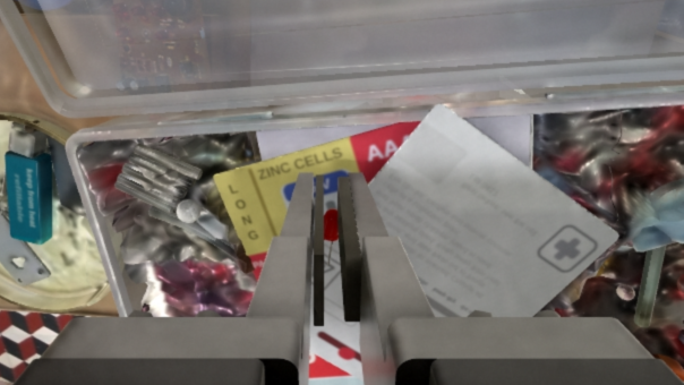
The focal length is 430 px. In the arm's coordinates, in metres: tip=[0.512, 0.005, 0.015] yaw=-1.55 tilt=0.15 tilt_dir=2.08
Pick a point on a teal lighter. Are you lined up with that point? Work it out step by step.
Teal lighter: pixel (25, 142)
Going straight down, the gripper lands at: (339, 158)
Gap right in the image ≈ -0.198 m
Gap up in the image ≈ -0.035 m, after correcting for the viewing angle (in raw pixels, the point is above the landing spot)
Image right, in the arm's axes = (cos(yaw), sin(yaw)) = (cos(-1.55), sin(-1.55)) = (0.021, -1.000)
Image up, in the arm's axes = (-sin(yaw), cos(yaw)) = (1.000, 0.021)
Move = gap right * image right + gap up * image up = -0.198 * (0.021, -1.000) + (-0.035) * (1.000, 0.021) = (-0.039, 0.197) m
Goal = tip + move = (0.512, 0.005) + (-0.039, 0.197) = (0.473, 0.202) m
Distance to move = sqrt((-0.039)^2 + 0.197^2) = 0.201 m
Lined up (within 0.02 m)? 0.201 >= 0.02, so no
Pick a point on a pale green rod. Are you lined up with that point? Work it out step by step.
Pale green rod: pixel (648, 297)
Going straight down, the gripper lands at: (339, 158)
Gap right in the image ≈ 0.119 m
Gap up in the image ≈ -0.056 m
Image right, in the arm's axes = (cos(yaw), sin(yaw)) = (cos(-1.55), sin(-1.55)) = (0.021, -1.000)
Image up, in the arm's axes = (-sin(yaw), cos(yaw)) = (1.000, 0.021)
Move = gap right * image right + gap up * image up = 0.119 * (0.021, -1.000) + (-0.056) * (1.000, 0.021) = (-0.054, -0.120) m
Goal = tip + move = (0.512, 0.005) + (-0.054, -0.120) = (0.458, -0.115) m
Distance to move = sqrt((-0.054)^2 + (-0.120)^2) = 0.132 m
Lined up (within 0.02 m)? 0.132 >= 0.02, so no
